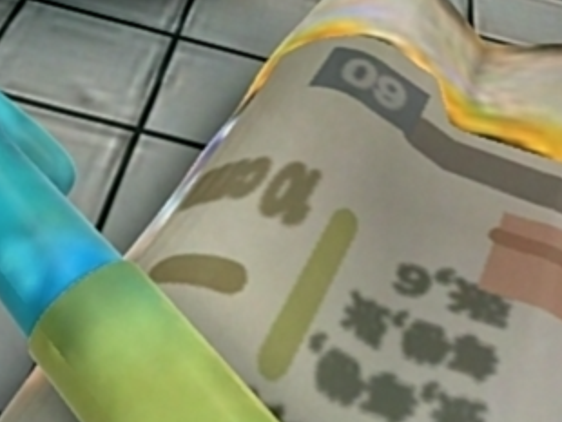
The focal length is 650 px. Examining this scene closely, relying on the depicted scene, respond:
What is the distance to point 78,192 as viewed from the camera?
0.508 feet

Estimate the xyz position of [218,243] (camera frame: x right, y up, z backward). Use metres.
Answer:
(-0.010, -0.005, -0.107)

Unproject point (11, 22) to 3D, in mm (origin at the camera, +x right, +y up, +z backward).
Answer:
(-77, 54, -177)

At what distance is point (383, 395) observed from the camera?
0.102 metres

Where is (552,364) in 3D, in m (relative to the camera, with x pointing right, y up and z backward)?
(0.042, -0.023, -0.108)

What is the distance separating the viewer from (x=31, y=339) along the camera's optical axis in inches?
3.12

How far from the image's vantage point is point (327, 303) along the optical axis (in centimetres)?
10.7

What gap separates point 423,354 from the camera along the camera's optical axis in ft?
0.349

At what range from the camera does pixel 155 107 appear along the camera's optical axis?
0.173 m

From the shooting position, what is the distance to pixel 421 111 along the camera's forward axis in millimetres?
133

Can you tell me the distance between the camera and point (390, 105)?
0.131 m

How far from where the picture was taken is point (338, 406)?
0.328 ft
